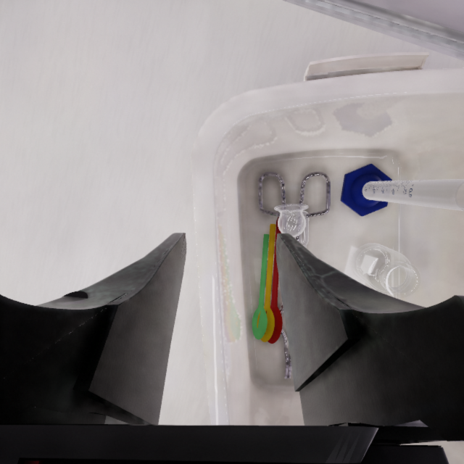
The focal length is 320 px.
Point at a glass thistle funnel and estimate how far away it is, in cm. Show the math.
Location: (295, 222)
Edge pixels: (277, 221), (305, 221)
Span in the image = 305 - 277 = 28 px
True span ≈ 2.9 cm
Depth = focal length * true span / span in the image = 320 * 2.9 / 28 = 33.1 cm
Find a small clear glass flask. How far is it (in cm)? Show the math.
Location: (380, 263)
Edge pixels: (353, 254), (418, 287)
Span in the image = sqrt((418 - 353)^2 + (287 - 254)^2) = 73 px
True span ≈ 7.8 cm
Depth = focal length * true span / span in the image = 320 * 7.8 / 73 = 34.2 cm
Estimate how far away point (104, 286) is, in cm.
8.5
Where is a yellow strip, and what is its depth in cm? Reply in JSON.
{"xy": [272, 231], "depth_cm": 36.6}
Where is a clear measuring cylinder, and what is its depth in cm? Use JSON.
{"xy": [375, 185], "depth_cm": 31.3}
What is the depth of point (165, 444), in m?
0.026
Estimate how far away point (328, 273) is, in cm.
9.5
